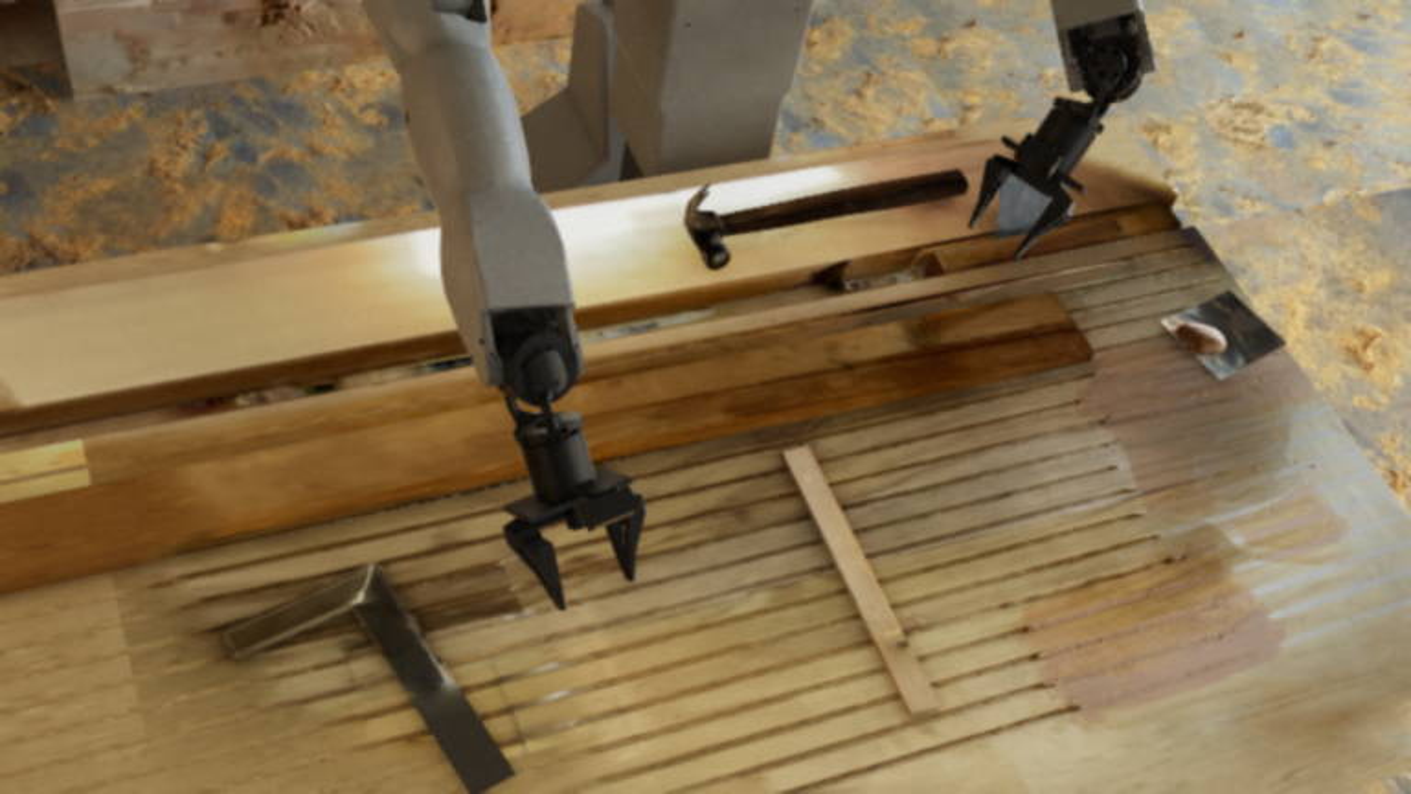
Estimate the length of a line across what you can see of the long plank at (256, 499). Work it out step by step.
Actual size ≈ 8.3 cm
Edges: (248, 453), (264, 536)
Apparent size = √((264 - 248)² + (536 - 453)²) = 85 px
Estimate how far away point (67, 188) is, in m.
2.871
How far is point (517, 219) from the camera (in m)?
1.558
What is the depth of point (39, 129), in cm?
294.8
